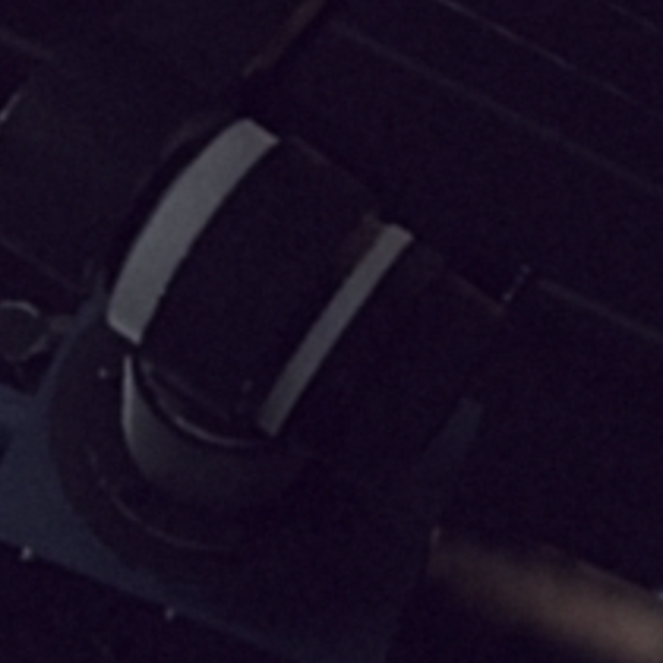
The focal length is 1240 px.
Check whether the distance from the camera to the spot at (121, 257) exceeds 0.9 m.
no
Which is nearest the camera out of the spot at (342, 26) and the spot at (159, 124)?
spot at (159, 124)
Kindly provide the distance between the spot at (121, 257) and the spot at (285, 430). (in meters) Digits only.
0.080
Range to the spot at (102, 39), in meters? Digits only.
0.443
Which one is more in the foreground, the spot at (285, 430) or the spot at (645, 36)?
spot at (285, 430)
How far is the spot at (342, 26) located from the spot at (645, 36), in meters? Digits only.
0.520
